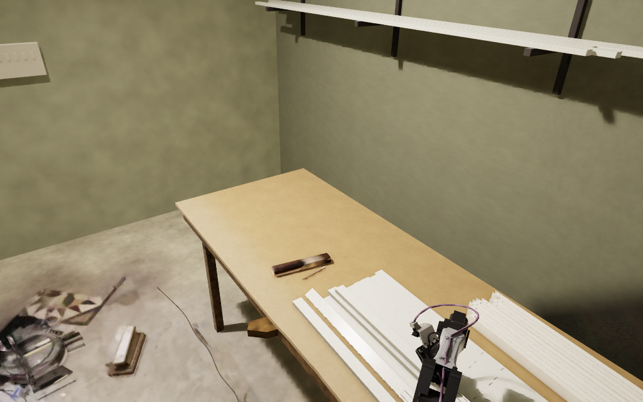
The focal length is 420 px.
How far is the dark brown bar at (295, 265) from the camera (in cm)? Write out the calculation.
Real size ≈ 28.2 cm
Endpoints: (271, 271), (330, 257)
Apparent size = sqrt((330 - 271)^2 + (271 - 257)^2) = 61 px
Depth = focal length * real size / apparent size = 420 * 28.2 / 61 = 194.2 cm
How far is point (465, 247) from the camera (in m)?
2.713
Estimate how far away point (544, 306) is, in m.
2.355
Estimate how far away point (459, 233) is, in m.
2.723
